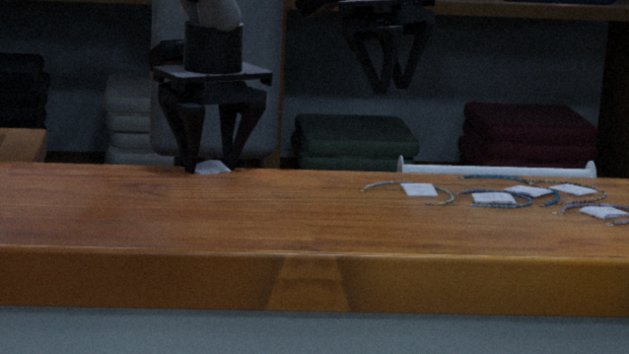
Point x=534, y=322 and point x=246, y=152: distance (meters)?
0.74 metres.

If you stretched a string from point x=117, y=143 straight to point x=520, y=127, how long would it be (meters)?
0.92 metres.

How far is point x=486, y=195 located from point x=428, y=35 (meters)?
0.27 metres.

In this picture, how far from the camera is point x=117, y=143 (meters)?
3.16 metres.

